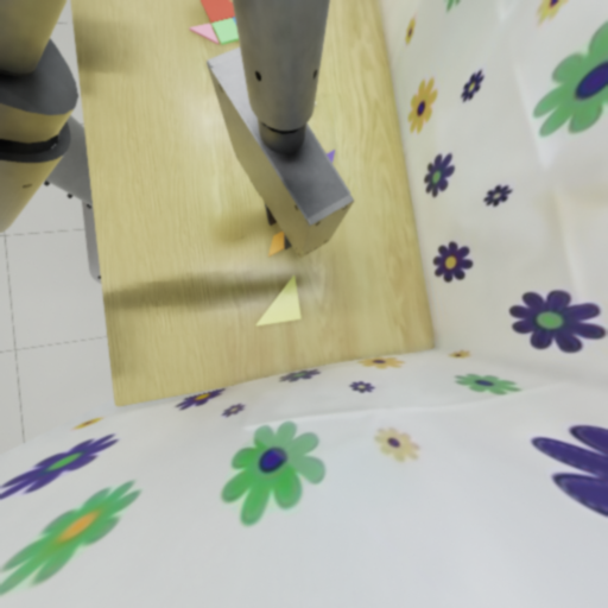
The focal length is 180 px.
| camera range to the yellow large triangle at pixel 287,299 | 32.5 centimetres |
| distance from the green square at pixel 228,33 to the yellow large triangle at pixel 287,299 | 52.2 centimetres |
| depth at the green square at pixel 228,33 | 33.6 centimetres |
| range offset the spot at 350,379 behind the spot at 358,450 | 10.0 centimetres |
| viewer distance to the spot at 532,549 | 6.9 centimetres |
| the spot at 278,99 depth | 9.9 centimetres |
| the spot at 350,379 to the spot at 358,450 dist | 10.3 centimetres |
